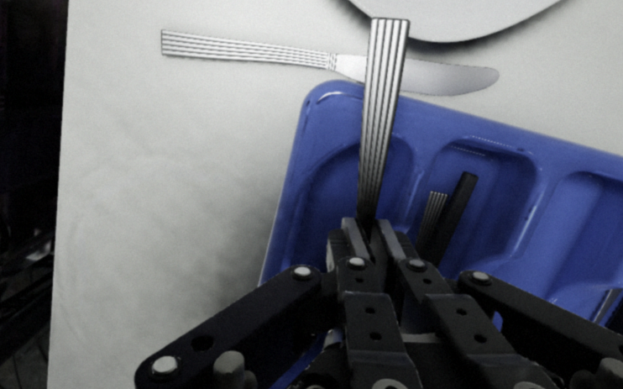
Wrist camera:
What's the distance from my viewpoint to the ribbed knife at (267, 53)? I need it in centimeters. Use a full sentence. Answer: Measured from the camera, the ribbed knife at (267, 53) is 23.8 centimeters away.
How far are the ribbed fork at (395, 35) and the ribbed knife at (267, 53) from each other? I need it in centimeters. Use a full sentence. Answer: A string stretched from the ribbed fork at (395, 35) to the ribbed knife at (267, 53) would measure 11.8 centimeters.
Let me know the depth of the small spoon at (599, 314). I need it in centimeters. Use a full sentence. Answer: The distance between the camera and the small spoon at (599, 314) comes out to 27.2 centimeters.
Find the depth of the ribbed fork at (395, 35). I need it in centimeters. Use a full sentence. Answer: Looking through the camera, the ribbed fork at (395, 35) is about 13.9 centimeters away.
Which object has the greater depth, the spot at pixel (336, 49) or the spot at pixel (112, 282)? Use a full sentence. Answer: Given the spot at pixel (336, 49) and the spot at pixel (112, 282), the farther one from the lens is the spot at pixel (112, 282).
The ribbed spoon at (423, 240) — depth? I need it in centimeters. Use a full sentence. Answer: From where the picture was taken, the ribbed spoon at (423, 240) is about 26.8 centimeters away.
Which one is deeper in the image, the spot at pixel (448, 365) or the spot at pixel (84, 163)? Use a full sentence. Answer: Between the spot at pixel (84, 163) and the spot at pixel (448, 365), the more distant from the lens is the spot at pixel (84, 163).
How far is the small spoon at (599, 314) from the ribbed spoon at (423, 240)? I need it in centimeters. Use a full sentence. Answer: As the crow flies, the small spoon at (599, 314) to the ribbed spoon at (423, 240) is 13.6 centimeters.
